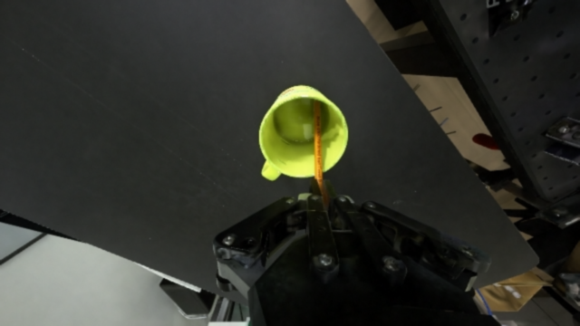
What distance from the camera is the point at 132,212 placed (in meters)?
0.353

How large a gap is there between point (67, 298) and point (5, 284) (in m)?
0.221

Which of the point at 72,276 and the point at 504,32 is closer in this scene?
the point at 504,32

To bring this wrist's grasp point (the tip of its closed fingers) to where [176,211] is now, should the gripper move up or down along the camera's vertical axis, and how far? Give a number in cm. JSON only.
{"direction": "down", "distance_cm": 7.4}

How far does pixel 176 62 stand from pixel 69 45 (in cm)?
13.2

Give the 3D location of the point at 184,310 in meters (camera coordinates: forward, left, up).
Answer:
(1.208, 0.757, -1.055)

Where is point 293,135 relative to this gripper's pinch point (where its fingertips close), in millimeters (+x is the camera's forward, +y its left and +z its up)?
(84, 24, 67)

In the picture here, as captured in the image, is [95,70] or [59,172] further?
[59,172]

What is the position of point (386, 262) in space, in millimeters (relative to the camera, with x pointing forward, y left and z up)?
(65, -37, -38)

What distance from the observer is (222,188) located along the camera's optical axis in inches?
12.43

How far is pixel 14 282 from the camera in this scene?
2.015 feet

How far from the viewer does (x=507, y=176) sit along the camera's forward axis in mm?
344

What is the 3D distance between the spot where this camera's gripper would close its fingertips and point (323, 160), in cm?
3.8

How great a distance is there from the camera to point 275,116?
23.8 cm

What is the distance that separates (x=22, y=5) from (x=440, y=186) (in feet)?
2.051

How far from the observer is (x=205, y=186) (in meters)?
0.315

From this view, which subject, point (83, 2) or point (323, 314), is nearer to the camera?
point (323, 314)

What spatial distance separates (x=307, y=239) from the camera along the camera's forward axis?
86 millimetres

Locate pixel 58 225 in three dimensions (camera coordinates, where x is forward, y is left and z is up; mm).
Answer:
(380, 522, -140)

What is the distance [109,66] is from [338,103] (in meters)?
0.309

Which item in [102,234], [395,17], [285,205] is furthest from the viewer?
[395,17]

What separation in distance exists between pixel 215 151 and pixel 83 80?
0.191 m

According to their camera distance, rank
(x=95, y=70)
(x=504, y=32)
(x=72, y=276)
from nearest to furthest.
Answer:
(x=504, y=32) < (x=95, y=70) < (x=72, y=276)

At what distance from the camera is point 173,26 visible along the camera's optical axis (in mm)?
199

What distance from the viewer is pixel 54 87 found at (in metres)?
0.236

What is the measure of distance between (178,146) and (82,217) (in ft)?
1.047

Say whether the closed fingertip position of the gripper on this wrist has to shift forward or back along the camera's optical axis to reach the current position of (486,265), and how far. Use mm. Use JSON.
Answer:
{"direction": "back", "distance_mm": 95}
